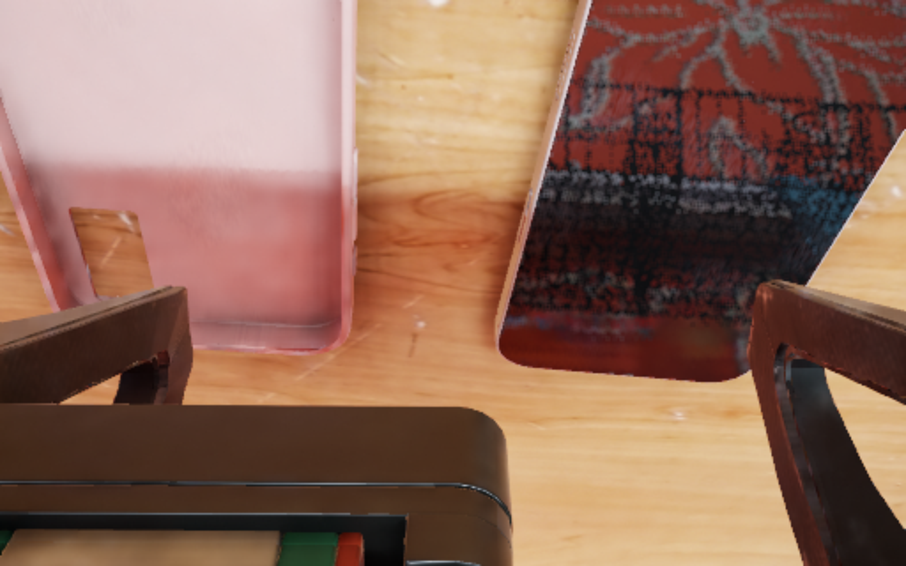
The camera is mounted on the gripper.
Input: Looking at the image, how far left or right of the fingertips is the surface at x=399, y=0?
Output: Left by 13 millimeters.
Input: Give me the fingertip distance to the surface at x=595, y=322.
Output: Approx. 99 millimeters.
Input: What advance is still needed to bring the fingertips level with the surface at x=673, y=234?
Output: Approx. 68 millimeters.
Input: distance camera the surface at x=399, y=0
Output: Approx. 191 millimeters.
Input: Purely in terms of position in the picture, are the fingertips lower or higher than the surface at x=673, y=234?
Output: Lower.
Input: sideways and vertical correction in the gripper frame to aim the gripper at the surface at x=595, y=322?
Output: Right by 34 millimeters, then down by 45 millimeters.
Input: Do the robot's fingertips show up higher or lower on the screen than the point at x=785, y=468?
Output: Higher.
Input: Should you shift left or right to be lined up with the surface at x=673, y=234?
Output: Right.
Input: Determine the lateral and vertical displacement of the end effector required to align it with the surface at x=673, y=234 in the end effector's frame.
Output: Right by 48 millimeters, then down by 14 millimeters.
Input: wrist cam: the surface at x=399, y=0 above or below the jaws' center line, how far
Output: Up by 41 millimeters.
